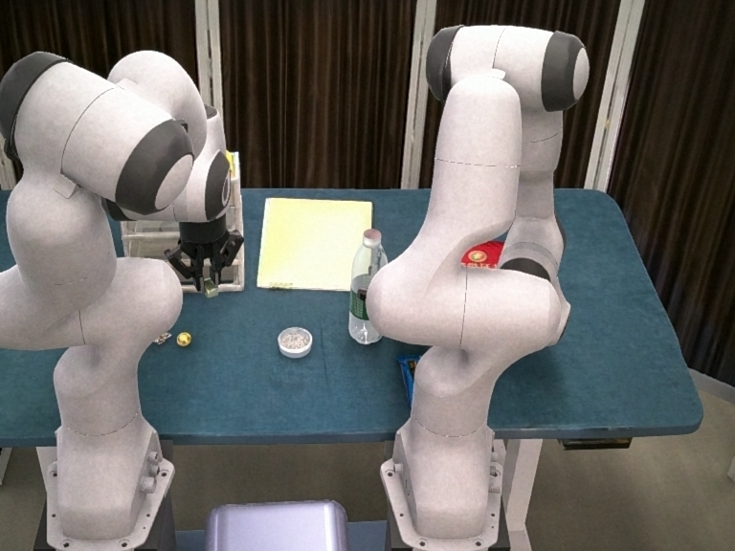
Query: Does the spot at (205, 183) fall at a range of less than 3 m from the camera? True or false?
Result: true
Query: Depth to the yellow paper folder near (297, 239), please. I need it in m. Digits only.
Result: 2.05
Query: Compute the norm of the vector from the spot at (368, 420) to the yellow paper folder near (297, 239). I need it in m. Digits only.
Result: 0.50
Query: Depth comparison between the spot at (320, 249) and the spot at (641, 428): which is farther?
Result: spot at (320, 249)
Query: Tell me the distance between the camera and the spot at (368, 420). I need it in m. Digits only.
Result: 1.69
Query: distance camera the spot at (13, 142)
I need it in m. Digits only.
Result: 1.08
